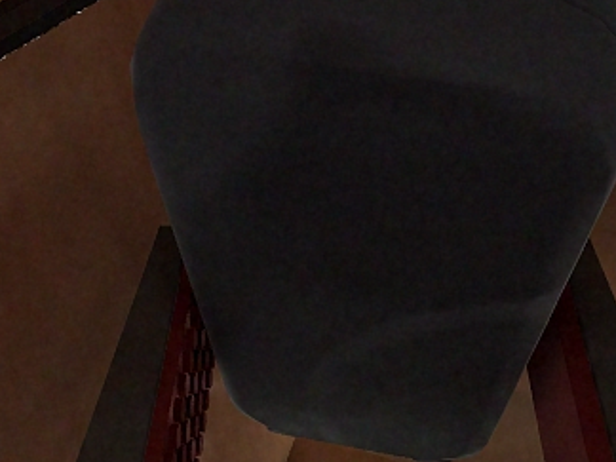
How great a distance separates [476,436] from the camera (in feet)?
0.450

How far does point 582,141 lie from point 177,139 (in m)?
0.040

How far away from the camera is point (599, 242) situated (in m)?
0.156

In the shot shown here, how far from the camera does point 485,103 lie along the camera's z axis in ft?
0.235

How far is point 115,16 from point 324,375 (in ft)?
0.200

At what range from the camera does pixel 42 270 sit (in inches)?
4.49

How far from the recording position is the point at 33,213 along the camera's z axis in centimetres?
10.8

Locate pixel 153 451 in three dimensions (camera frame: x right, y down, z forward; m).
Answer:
(-0.019, 0.027, 0.103)

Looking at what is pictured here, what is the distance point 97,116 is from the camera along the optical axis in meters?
0.116

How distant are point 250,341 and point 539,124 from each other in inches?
2.54

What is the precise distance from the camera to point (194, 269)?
0.359 ft

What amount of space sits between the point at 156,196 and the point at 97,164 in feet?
0.073

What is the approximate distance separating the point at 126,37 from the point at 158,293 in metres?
0.037

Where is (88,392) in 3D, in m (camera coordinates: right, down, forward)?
(-0.036, 0.026, 0.138)

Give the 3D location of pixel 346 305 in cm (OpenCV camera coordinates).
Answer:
(0.5, 1.0, 10.7)

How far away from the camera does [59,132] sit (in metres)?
0.108

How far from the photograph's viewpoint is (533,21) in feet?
0.241

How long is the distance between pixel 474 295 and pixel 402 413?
4.3 centimetres
